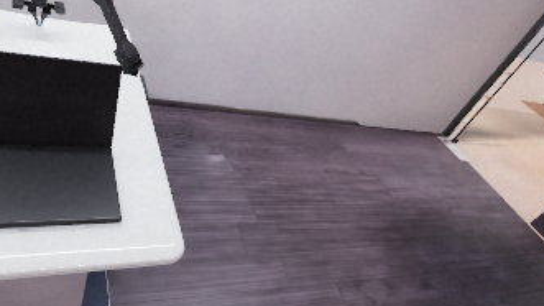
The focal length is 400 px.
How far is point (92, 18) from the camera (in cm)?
217.7
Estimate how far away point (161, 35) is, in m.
2.349
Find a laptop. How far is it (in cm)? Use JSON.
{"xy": [36, 165], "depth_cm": 103.0}
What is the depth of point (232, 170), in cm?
242.9
